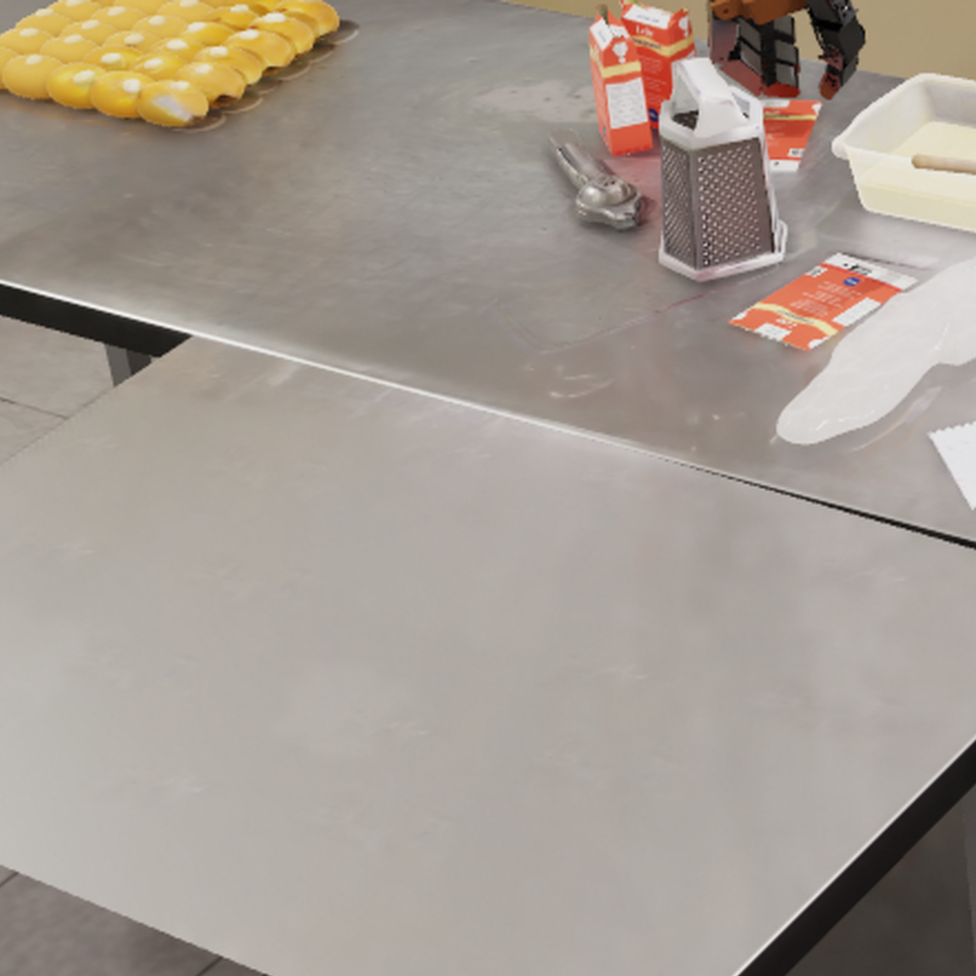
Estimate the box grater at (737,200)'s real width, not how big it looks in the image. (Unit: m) 0.11 metres.
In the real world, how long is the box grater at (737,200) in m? 0.20 metres.
